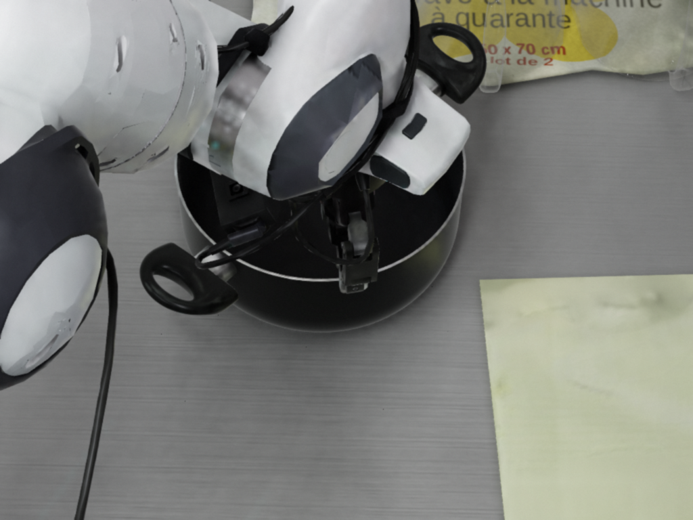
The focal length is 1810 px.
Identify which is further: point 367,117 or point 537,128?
point 537,128

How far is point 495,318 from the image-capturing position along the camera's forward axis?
1545 millimetres

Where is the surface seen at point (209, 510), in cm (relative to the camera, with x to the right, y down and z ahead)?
(-10.9, 19.9, 143.9)

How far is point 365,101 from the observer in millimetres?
1122

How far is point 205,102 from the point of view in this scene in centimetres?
91.6

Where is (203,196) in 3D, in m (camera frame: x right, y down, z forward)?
(-0.126, -0.056, 1.597)

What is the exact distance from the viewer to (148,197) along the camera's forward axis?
161.3 cm

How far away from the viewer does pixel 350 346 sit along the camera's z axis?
152.9cm

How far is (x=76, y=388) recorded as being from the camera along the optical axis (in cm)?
150.0

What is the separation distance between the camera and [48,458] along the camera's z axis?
146.3cm

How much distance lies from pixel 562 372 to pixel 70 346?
1.358 feet

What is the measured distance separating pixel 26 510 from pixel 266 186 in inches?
17.75

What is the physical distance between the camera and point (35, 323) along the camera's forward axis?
2.428 ft

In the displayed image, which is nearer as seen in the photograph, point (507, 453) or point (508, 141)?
point (507, 453)

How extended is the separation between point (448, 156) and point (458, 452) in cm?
33.8

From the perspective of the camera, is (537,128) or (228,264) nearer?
(228,264)

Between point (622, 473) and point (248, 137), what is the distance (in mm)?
522
